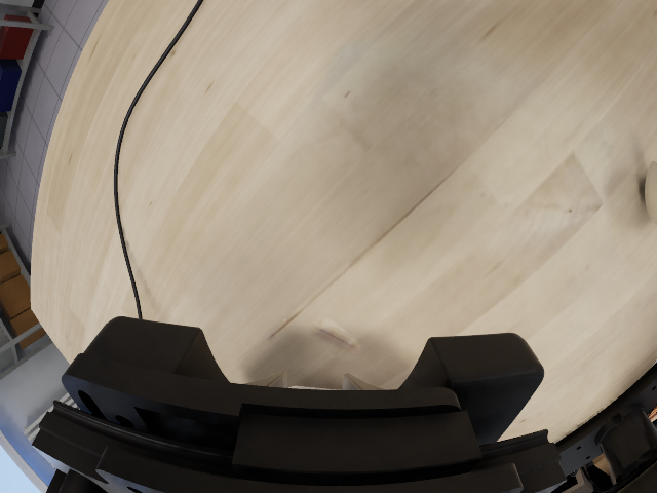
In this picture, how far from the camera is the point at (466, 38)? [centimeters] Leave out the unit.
14.1
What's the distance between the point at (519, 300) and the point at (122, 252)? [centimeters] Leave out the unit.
34.6
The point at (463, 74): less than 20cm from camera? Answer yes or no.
Yes.
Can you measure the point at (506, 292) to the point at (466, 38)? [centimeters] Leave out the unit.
16.6
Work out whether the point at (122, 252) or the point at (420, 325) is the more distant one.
point at (122, 252)
